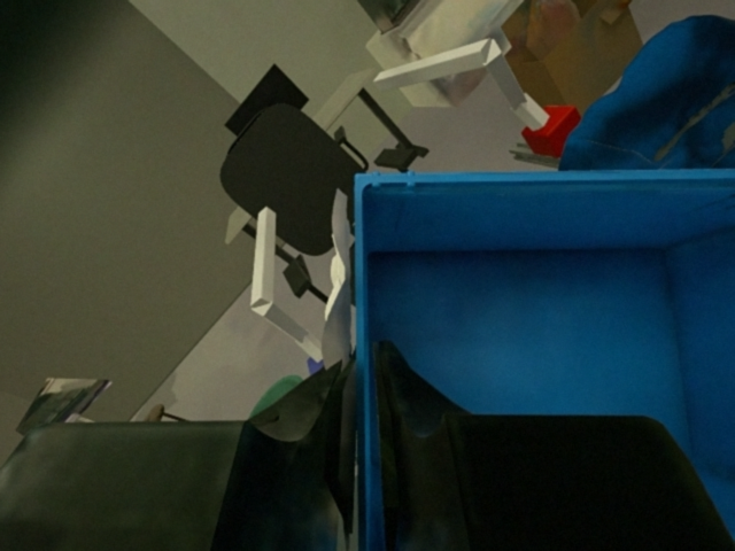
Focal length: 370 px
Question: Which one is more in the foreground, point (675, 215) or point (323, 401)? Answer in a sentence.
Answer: It looks like point (323, 401) is nearer.

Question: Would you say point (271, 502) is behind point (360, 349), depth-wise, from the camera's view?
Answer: no

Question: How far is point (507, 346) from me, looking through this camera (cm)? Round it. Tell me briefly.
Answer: 22cm from the camera.

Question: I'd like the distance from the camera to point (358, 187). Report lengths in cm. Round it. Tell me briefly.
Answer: Depth: 13cm.

